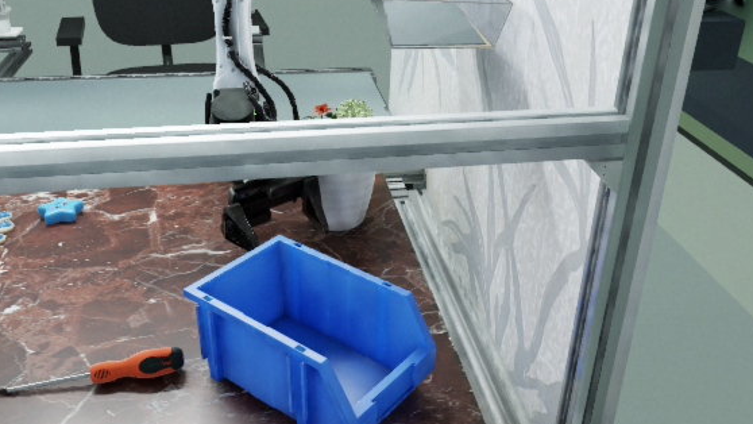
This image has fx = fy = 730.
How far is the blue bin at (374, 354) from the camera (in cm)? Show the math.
True span ≈ 25.9 cm
Opposite edges: (211, 272), (408, 395)
Span in the image = √((408 − 211)² + (395 − 272)²) = 232 px
Distance from the camera = focal length × true span / span in the image = 730 × 25.9 / 232 = 81.5 cm
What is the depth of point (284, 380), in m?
0.766
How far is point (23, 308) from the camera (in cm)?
94.1
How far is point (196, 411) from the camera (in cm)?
79.4
